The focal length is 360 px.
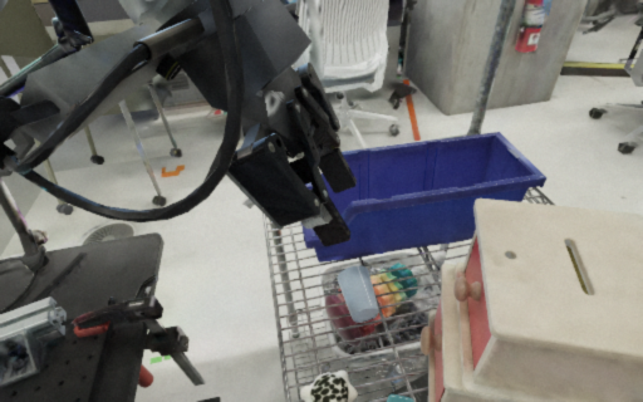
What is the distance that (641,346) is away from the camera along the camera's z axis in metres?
0.243

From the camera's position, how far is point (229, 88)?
0.354 ft

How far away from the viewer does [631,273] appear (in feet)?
0.940

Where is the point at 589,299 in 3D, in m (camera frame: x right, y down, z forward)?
(0.203, 0.075, 0.271)

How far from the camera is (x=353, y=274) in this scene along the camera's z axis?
0.515m

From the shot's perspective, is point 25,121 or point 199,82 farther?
point 199,82

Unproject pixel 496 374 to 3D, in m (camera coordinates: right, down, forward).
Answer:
(0.150, 0.149, 0.306)

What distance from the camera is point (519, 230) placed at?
328mm

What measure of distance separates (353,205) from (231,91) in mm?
396

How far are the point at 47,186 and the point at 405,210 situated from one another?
0.438 m

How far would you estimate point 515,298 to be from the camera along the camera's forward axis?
0.275m

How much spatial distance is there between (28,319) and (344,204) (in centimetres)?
47.6

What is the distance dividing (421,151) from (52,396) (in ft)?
1.983

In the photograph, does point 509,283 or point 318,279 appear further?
point 318,279

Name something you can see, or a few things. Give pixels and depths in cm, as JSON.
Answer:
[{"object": "light blue cup", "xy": [356, 280], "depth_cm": 50.9}]

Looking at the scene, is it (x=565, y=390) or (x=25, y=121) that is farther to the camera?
(x=565, y=390)

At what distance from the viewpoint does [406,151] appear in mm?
609

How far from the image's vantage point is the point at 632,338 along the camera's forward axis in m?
0.247
